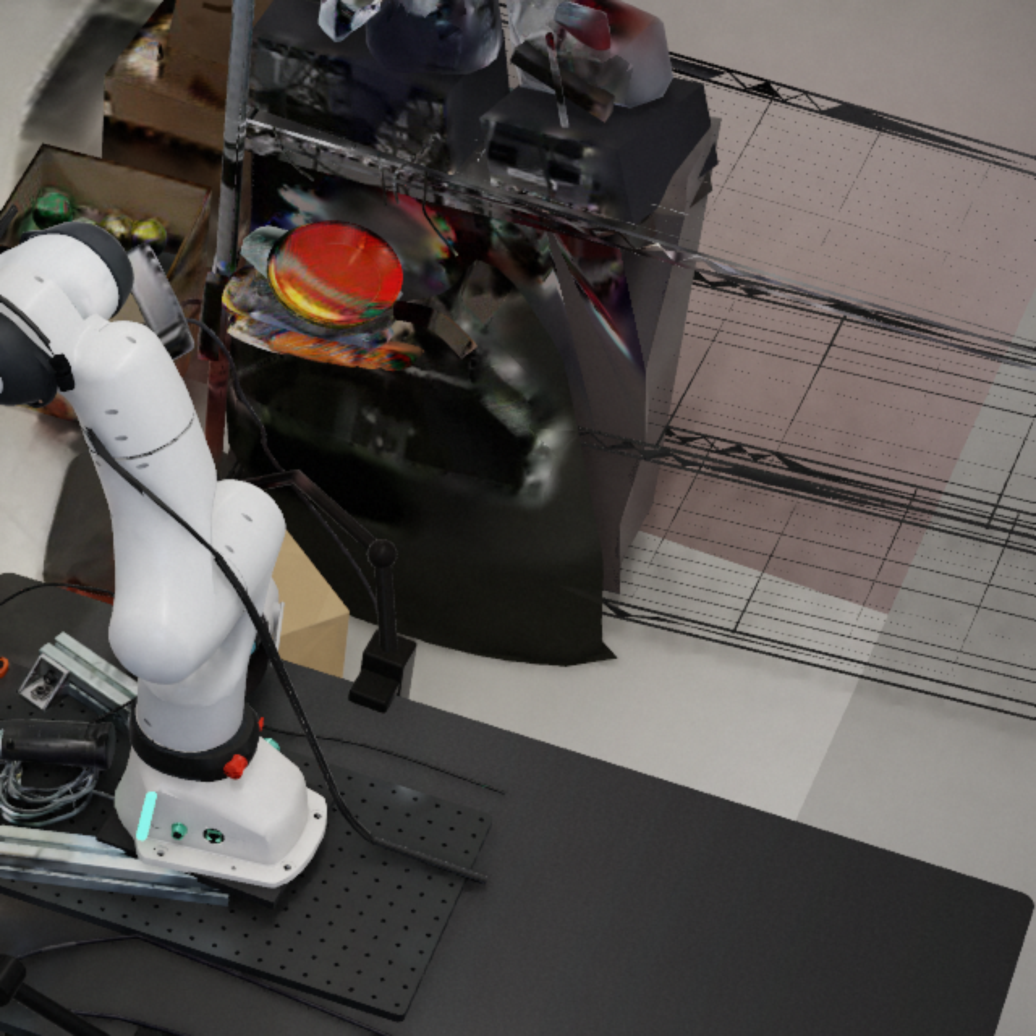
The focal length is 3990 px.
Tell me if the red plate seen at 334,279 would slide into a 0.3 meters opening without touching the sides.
Yes
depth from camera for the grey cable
Around 4.23 meters
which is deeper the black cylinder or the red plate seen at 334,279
The red plate
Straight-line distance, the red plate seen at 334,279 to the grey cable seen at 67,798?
Around 1.07 meters
